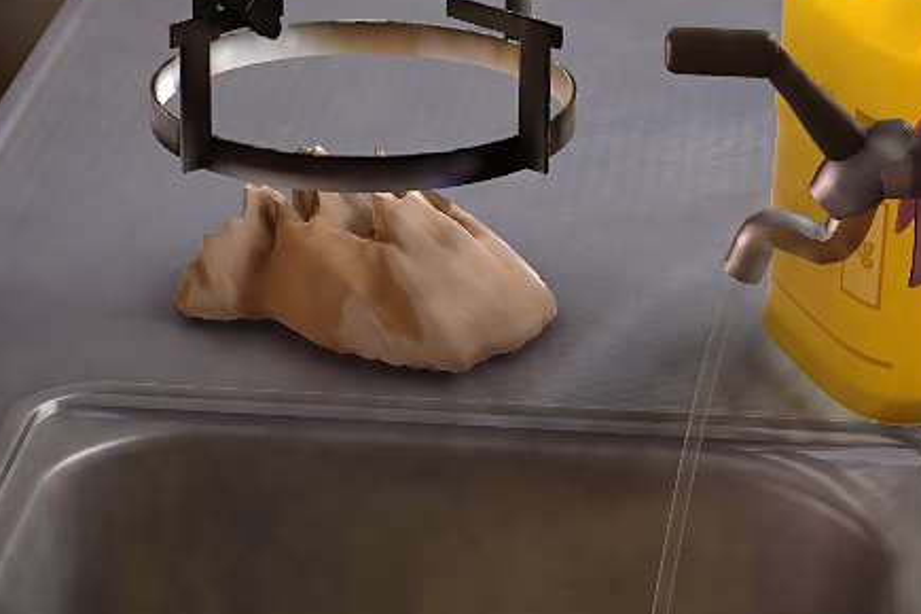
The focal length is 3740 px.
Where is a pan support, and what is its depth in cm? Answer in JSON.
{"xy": [452, 166], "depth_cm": 154.4}
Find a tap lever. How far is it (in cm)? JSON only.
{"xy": [708, 49], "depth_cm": 130.5}
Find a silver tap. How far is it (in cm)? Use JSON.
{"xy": [883, 155], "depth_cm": 131.0}
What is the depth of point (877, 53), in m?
1.53
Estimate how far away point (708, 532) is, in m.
1.57
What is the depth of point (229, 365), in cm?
163.3
